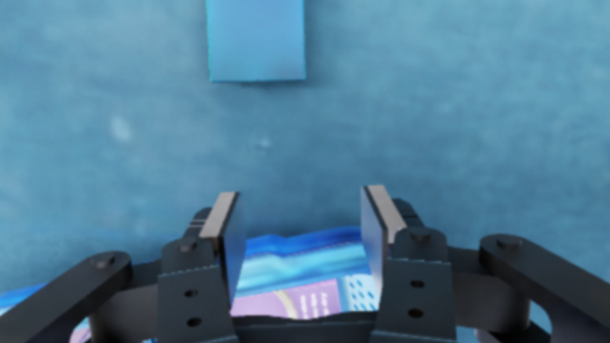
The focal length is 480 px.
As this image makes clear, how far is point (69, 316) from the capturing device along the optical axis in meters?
0.092

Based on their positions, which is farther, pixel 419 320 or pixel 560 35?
pixel 560 35

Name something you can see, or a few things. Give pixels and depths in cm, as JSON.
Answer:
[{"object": "blue box", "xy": [266, 3], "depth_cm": 25.2}]

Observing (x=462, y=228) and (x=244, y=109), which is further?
(x=462, y=228)

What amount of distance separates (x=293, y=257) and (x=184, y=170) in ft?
0.411

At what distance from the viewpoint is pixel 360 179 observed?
31.4 cm

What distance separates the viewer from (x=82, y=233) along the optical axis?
309 mm

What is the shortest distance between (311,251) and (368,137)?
12.0cm

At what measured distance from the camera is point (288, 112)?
303 millimetres

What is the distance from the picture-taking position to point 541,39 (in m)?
0.304

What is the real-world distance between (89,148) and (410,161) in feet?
0.681

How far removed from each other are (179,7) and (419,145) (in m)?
0.176

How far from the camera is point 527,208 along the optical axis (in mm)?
326

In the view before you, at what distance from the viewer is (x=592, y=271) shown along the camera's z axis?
1.109 ft

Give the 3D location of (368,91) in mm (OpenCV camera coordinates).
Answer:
(40, -51, 303)

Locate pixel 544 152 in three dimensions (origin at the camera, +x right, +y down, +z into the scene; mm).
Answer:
(157, -13, 319)

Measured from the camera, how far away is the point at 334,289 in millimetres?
275

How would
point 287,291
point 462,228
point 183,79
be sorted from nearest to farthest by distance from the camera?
point 287,291 → point 183,79 → point 462,228
